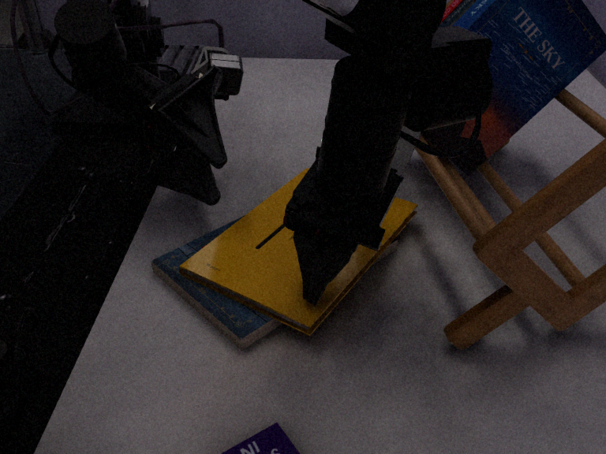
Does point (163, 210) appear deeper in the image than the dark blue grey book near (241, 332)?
Yes
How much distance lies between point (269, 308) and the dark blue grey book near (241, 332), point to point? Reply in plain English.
approx 0.032 m
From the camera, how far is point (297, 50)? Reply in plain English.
1.164 m.
